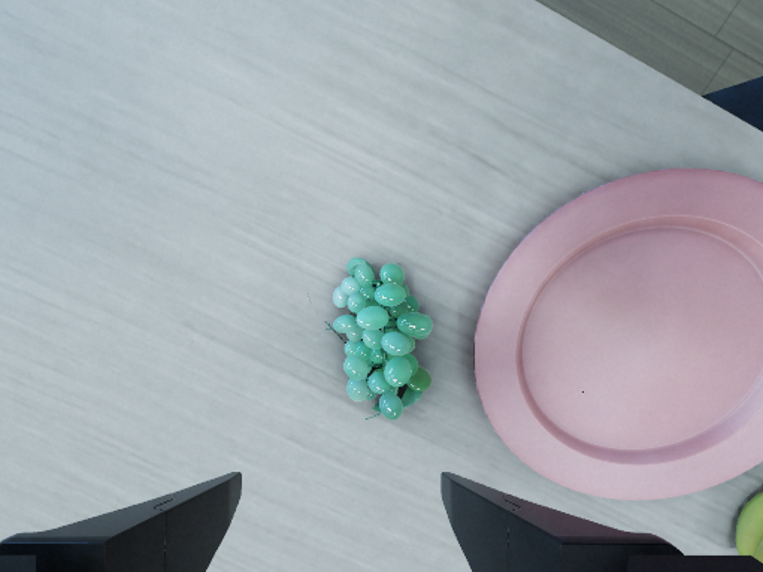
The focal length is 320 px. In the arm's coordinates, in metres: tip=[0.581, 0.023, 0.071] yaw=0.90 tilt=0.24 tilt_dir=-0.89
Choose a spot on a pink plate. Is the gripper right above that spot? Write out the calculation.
Pink plate: pixel (654, 293)
Spot straight below the gripper: (351, 372)
Offset right in the picture ≈ 0.214 m
Offset up in the picture ≈ 0.055 m
Picture right, in the arm's axes = (cos(yaw), sin(yaw)) = (cos(0.90), sin(0.90)) = (0.622, 0.783)
Picture up, in the arm's axes = (-sin(yaw), cos(yaw)) = (-0.783, 0.622)
Move = offset right · picture right + offset up · picture up = 0.214 · (0.622, 0.783) + 0.055 · (-0.783, 0.622) = (0.090, 0.202) m
Goal = tip + move = (0.581, 0.023) + (0.090, 0.202) = (0.671, 0.225) m
Distance to move = √(0.090² + 0.202²) = 0.221 m
Lined up (within 0.02 m)? 0.221 ≥ 0.02, so no
